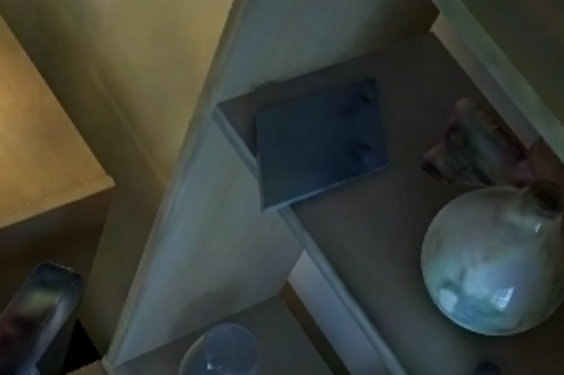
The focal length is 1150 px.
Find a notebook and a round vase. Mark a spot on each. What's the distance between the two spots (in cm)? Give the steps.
Notebook: at (312, 164), depth ≈ 92.5 cm
Round vase: at (519, 270), depth ≈ 81.7 cm
Offset in the image plane ≈ 16.7 cm
Depth offset = 92.5 − 81.7 = 10.8 cm
Straight-line distance = √(offset in the image plane² + depth offset²) = √(16.7² + 10.8²) = 19.9 cm
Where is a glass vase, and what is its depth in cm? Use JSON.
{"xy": [202, 372], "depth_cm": 124.6}
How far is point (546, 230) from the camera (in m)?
0.808
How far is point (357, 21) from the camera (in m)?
0.954
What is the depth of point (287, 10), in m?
0.878
